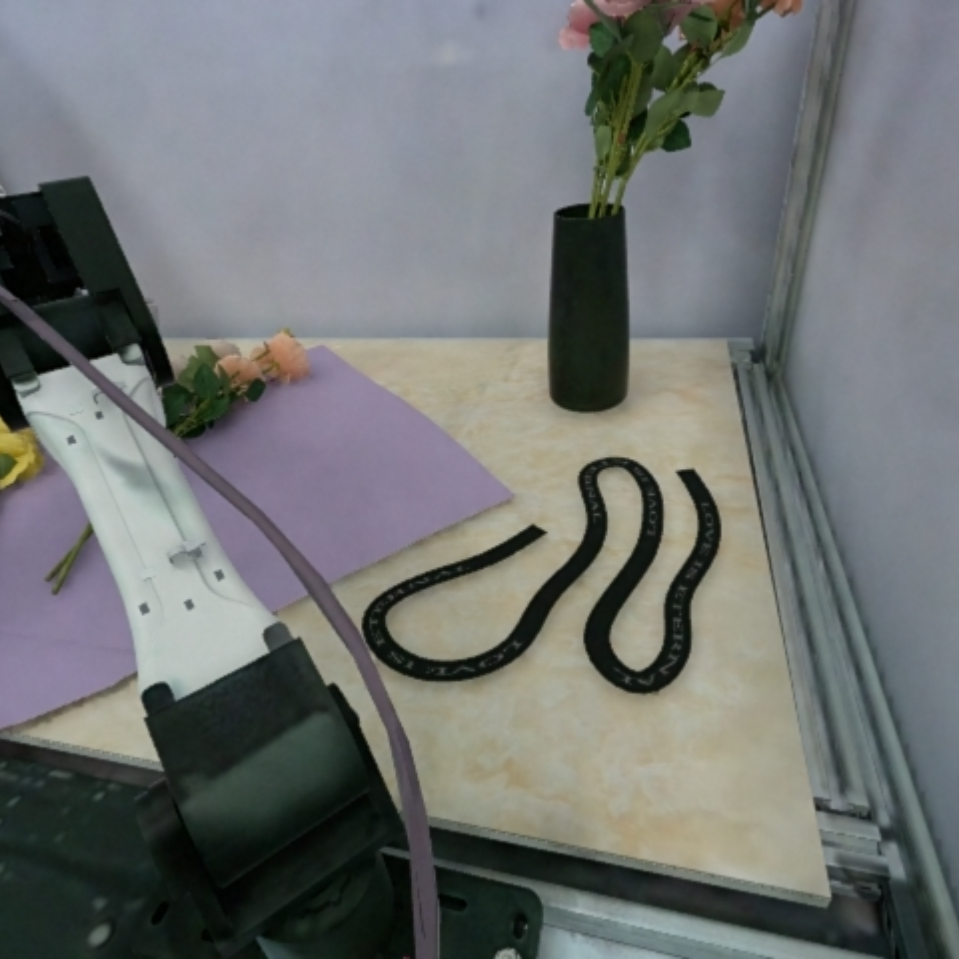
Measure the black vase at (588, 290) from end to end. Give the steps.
Actual span ~ 22.5 cm
Edge pixels: (588, 204), (588, 413)
Apparent span = 413 - 204 = 209 px
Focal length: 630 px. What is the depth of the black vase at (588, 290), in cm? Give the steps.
Depth = focal length * actual span / apparent span = 630 * 22.5 / 209 = 67.8 cm
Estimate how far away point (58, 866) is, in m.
0.37
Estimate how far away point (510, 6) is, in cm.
73.4
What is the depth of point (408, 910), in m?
0.31
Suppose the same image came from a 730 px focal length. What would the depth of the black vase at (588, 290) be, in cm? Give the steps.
Depth = focal length * actual span / apparent span = 730 * 22.5 / 209 = 78.6 cm
